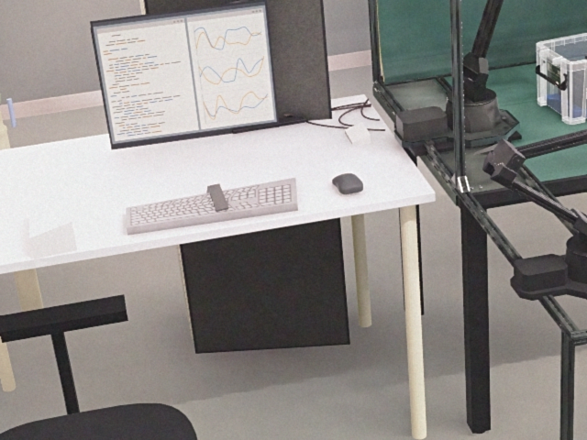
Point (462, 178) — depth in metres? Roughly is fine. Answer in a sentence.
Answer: Point (462, 178) sits about 2.8m away.
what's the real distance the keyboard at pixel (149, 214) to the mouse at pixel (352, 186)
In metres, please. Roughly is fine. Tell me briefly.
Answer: approx 0.5m
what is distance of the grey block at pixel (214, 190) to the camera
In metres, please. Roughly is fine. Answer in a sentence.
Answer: It's about 2.9m away.
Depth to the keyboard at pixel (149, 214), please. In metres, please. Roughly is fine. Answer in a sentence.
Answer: It's about 2.8m away.
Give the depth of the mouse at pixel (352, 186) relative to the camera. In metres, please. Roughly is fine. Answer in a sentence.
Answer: It's 2.9m away.
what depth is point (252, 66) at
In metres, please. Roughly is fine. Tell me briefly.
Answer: Around 3.2m.
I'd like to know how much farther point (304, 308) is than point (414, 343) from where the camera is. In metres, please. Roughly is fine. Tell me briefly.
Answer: 0.5m, approximately.
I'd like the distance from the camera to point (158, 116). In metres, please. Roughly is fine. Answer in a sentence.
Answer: It's about 3.2m away.
